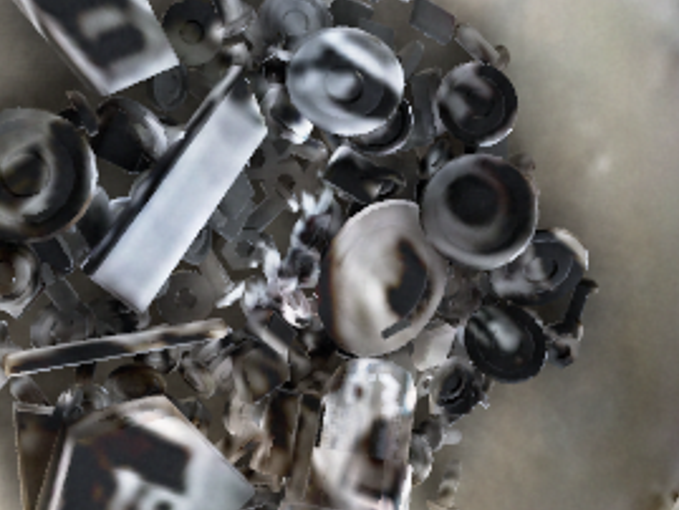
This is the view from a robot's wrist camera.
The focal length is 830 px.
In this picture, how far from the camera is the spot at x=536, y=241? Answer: 17.7 cm
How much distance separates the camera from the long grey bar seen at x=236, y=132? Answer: 13.2 cm
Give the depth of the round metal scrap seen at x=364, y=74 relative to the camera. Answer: 13.7 cm
